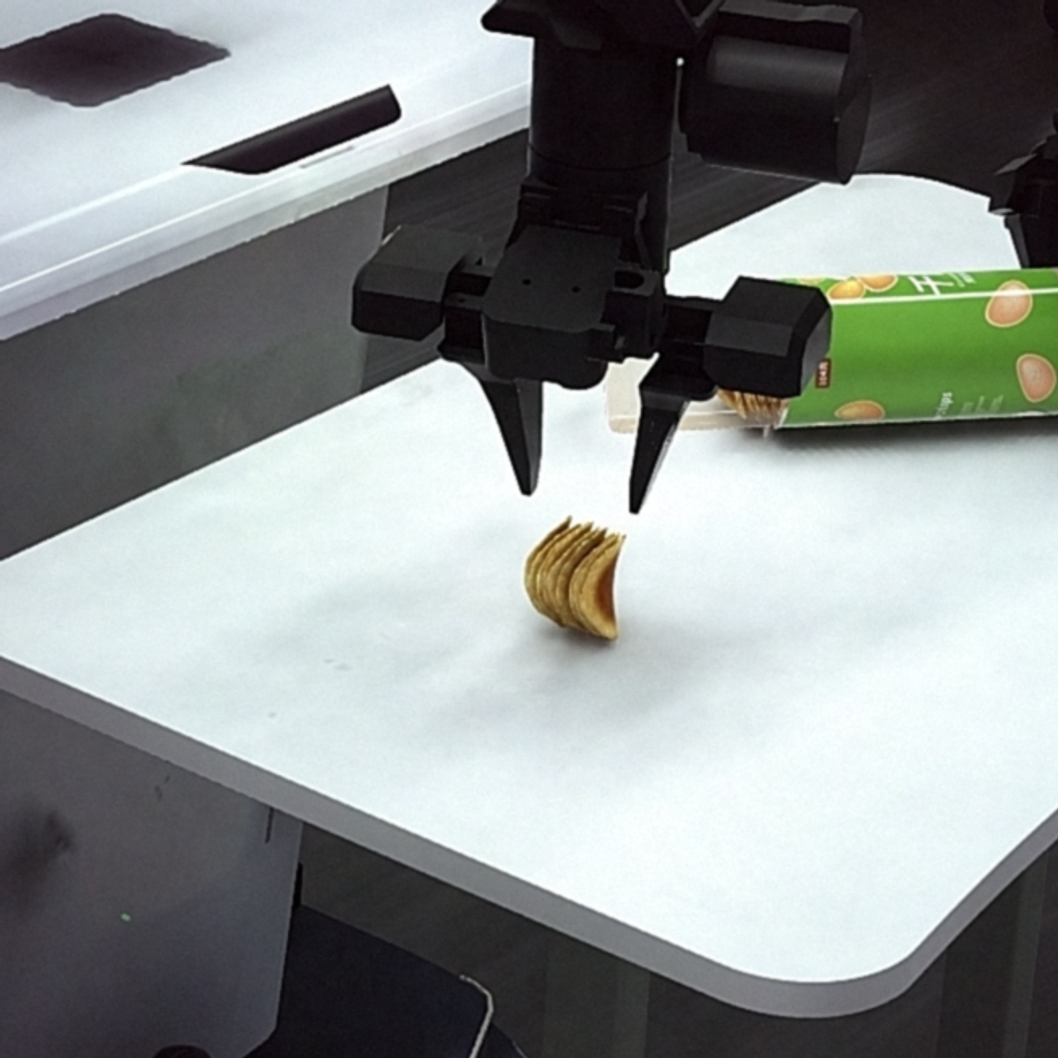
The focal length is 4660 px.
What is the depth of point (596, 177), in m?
1.816
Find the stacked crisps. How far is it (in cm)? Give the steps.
Location: (565, 597)
Endpoints: (569, 625), (577, 524)
Apparent size = √((577 - 569)² + (625 - 524)²) = 101 px
True size ≈ 4.2 cm
Depth = focal length × true size / apparent size = 4660 × 4.2 / 101 = 193.8 cm
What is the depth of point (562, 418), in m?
2.118
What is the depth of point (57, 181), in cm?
210.5
